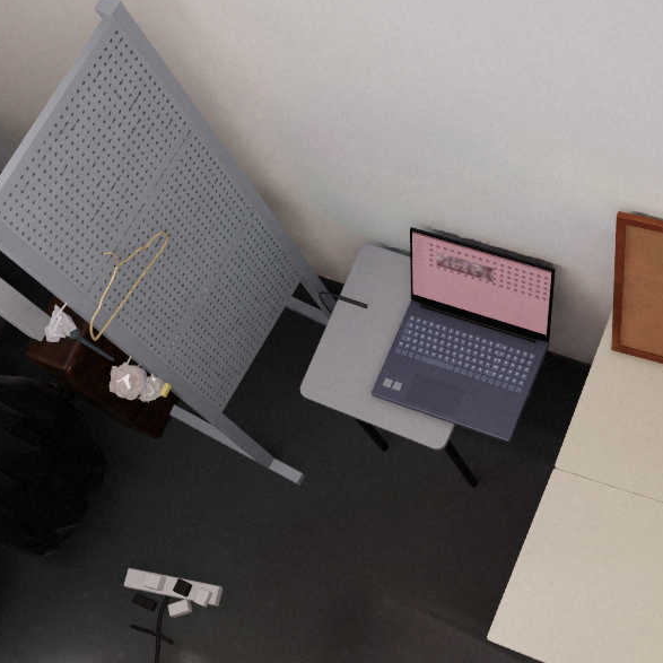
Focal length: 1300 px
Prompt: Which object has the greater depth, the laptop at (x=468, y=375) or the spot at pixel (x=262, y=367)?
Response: The spot at pixel (x=262, y=367), I'd say.

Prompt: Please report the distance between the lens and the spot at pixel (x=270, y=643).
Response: That's 3.61m.

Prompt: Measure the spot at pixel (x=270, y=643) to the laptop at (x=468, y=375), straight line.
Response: That's roughly 1.05m.

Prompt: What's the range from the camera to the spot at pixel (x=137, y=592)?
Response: Somewhere near 3.78m.

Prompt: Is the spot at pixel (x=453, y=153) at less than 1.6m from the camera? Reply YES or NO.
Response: NO

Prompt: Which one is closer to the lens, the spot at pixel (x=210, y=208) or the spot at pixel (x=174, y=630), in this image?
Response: The closer one is the spot at pixel (x=210, y=208).

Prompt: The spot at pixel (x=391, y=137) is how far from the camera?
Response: About 2.71m from the camera.

